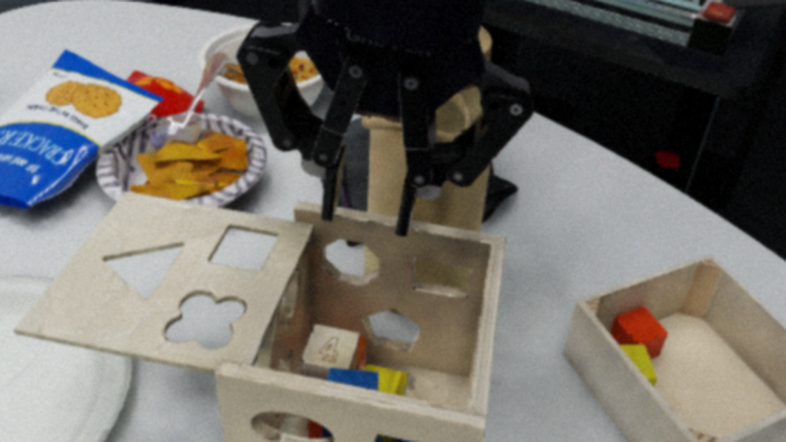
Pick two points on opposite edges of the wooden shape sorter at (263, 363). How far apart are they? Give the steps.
Actual span ~ 25.8 cm
Edge pixels: (20, 320), (487, 403)
Span in the image = sqrt((487 - 20)**2 + (403 - 320)**2) = 474 px
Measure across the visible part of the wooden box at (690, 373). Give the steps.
Actual span ~ 14.4 cm
Edge pixels: (617, 428), (773, 312)
Span in the image = sqrt((773 - 617)**2 + (428 - 312)**2) = 194 px
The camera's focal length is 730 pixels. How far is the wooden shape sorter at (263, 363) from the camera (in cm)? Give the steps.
Depth = focal length * actual span / span in the image = 730 * 25.8 / 474 = 39.7 cm
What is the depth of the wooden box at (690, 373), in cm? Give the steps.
Depth = focal length * actual span / span in the image = 730 * 14.4 / 194 = 54.2 cm
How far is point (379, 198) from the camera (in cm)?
53.6
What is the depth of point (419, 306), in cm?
50.4
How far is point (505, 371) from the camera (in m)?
0.549
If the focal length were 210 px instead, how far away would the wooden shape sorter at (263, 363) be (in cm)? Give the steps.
Depth = focal length * actual span / span in the image = 210 * 25.8 / 474 = 11.4 cm
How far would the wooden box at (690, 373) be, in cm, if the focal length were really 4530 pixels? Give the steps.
Depth = focal length * actual span / span in the image = 4530 * 14.4 / 194 = 336.2 cm
